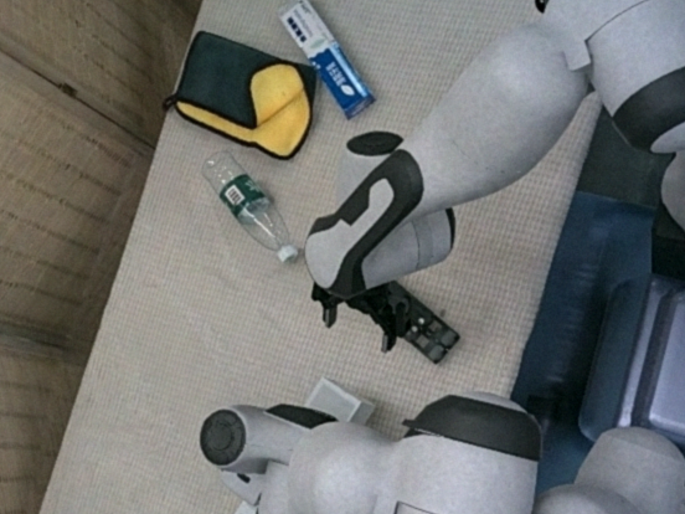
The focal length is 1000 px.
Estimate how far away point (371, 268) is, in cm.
113.2
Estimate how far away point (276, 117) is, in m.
1.701
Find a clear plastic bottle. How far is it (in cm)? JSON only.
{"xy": [267, 227], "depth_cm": 163.2}
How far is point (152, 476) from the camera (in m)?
1.714
